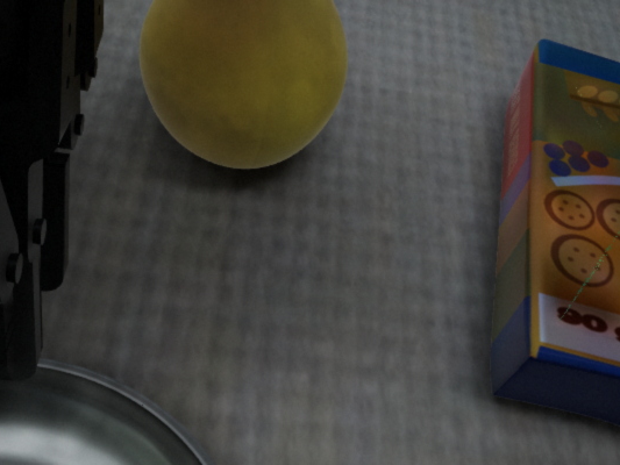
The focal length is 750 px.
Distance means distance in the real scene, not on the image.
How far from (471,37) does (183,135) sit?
17.3 centimetres

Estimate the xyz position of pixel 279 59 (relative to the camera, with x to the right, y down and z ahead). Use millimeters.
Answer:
(-9, -54, 234)

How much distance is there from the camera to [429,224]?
0.929 ft

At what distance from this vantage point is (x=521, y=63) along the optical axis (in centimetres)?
35.8

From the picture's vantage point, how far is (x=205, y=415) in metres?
0.220

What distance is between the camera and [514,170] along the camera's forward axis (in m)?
0.285

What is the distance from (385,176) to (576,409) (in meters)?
0.111

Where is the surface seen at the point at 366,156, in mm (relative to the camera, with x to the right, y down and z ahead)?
(23, -30, 299)

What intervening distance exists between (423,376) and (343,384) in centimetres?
2.7

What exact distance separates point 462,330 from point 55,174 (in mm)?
146

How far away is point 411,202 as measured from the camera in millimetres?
288

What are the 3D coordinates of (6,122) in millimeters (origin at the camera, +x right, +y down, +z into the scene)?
(-50, -18, 126)

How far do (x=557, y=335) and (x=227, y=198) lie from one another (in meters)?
0.123

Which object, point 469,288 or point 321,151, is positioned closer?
point 469,288

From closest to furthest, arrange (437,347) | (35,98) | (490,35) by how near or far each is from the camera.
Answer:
(35,98)
(437,347)
(490,35)

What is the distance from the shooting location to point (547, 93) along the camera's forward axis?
0.288 m

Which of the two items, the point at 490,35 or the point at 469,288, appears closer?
the point at 469,288

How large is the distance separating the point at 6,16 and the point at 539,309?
0.167 meters

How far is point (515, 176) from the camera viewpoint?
11.04 inches

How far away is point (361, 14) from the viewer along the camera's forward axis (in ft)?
1.167

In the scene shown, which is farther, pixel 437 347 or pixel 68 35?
pixel 437 347

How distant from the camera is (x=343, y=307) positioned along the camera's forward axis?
253 millimetres

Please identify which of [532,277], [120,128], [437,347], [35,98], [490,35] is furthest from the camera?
[490,35]
